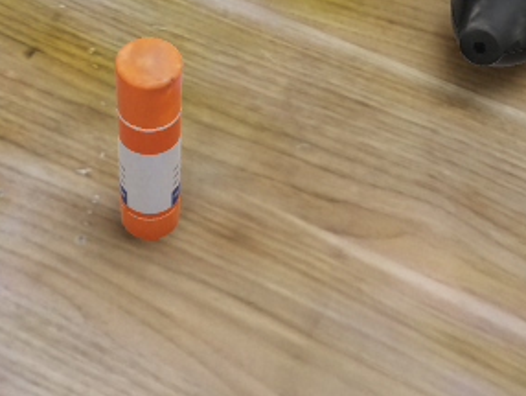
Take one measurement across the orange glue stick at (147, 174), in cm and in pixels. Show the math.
True span ≈ 2.5 cm
Edge pixels: (119, 174), (180, 174)
Span in the image = 180 − 119 = 61 px
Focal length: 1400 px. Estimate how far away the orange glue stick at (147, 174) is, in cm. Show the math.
Distance = focal length × true span ÷ span in the image = 1400 × 2.5 ÷ 61 = 57.4 cm
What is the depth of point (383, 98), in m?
0.662
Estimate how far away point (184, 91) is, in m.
0.669
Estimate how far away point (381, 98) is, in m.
0.662
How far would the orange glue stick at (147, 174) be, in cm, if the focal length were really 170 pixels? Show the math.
Distance = focal length × true span ÷ span in the image = 170 × 2.5 ÷ 61 = 7.0 cm
